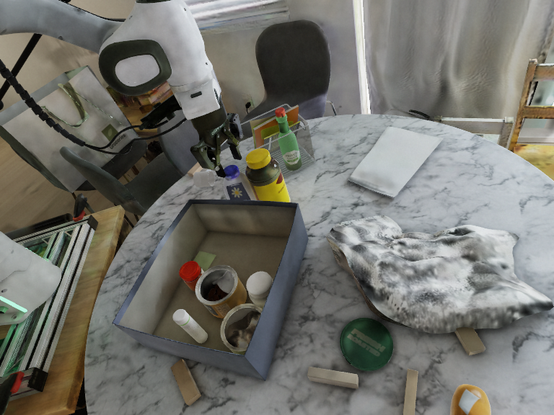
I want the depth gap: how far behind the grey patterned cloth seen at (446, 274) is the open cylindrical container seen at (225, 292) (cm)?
9.5
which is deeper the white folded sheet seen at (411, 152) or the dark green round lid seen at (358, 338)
white folded sheet
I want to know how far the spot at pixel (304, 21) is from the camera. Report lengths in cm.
164.3
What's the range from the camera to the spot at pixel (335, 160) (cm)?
90.0
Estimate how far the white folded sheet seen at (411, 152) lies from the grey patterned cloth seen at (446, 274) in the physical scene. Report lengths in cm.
37.5
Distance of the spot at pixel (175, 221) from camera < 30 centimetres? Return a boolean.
false
